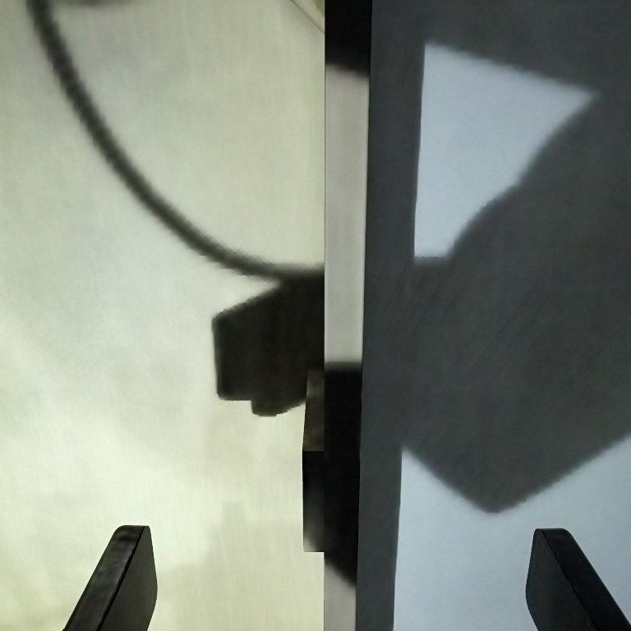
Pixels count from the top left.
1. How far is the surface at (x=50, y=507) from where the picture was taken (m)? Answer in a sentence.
It's 0.197 metres away.
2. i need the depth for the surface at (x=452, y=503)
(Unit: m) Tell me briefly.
0.200 metres from the camera.
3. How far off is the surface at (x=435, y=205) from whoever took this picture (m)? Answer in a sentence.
It's roughly 0.165 metres from the lens.
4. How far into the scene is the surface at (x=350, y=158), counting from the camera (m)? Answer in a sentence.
That's 0.108 metres.
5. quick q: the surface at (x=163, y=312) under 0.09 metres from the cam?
No.
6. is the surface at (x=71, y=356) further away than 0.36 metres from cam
No.
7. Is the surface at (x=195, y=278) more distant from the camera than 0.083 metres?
Yes.
